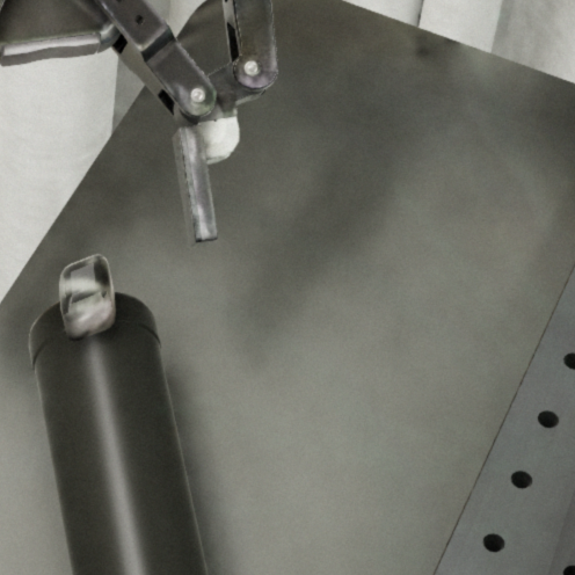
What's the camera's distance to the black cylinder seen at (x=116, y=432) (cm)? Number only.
73
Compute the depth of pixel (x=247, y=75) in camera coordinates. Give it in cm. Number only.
76
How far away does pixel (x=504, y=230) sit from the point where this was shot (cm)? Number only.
85
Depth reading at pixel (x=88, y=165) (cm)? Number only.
150
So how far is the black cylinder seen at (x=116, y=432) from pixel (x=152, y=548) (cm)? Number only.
4
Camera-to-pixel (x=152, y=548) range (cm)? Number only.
71
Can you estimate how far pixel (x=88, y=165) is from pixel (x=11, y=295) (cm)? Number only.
70
